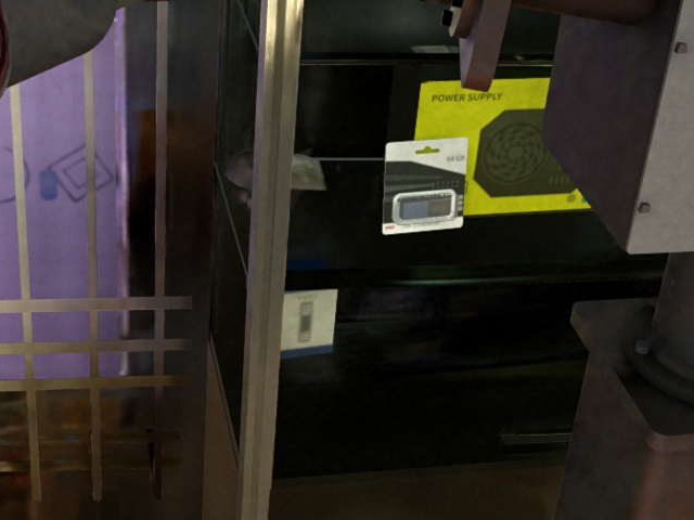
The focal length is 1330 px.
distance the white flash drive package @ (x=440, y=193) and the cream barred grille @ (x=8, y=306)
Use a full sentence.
As the crow flies, the white flash drive package @ (x=440, y=193) to the cream barred grille @ (x=8, y=306) is 64 cm.
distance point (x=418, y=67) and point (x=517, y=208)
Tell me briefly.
Point (x=418, y=67) and point (x=517, y=208) sit about 22 cm from each other.
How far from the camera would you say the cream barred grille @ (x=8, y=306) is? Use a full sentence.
The scene depth at the cream barred grille @ (x=8, y=306) is 179 cm.
